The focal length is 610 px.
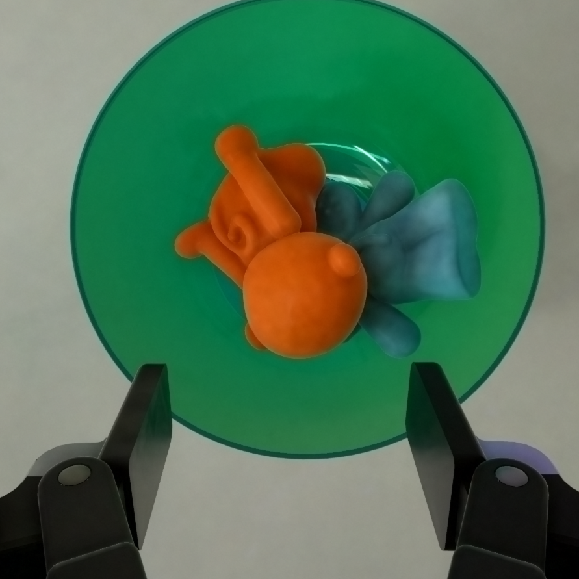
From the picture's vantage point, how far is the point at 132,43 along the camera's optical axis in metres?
0.286

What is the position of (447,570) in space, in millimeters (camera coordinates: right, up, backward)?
(69, -123, -271)

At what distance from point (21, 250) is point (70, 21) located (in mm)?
111

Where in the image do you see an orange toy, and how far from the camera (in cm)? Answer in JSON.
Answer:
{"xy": [269, 192], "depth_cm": 21.5}

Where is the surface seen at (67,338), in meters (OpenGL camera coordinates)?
(-0.104, -0.023, -0.286)

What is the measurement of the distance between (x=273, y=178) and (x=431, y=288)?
0.071 m

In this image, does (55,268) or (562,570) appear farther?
(55,268)

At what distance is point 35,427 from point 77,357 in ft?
0.125

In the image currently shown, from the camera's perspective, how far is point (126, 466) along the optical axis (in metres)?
0.108

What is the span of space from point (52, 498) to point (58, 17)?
0.263m

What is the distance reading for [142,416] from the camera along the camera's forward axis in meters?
0.120

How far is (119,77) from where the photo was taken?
286mm

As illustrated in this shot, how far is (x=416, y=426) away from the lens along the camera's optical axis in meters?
0.139

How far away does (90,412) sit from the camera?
28.4 cm

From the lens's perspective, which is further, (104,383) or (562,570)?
(104,383)

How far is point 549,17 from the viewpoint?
272 mm

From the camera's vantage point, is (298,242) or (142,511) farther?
(298,242)

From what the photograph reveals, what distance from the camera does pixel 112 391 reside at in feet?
0.930
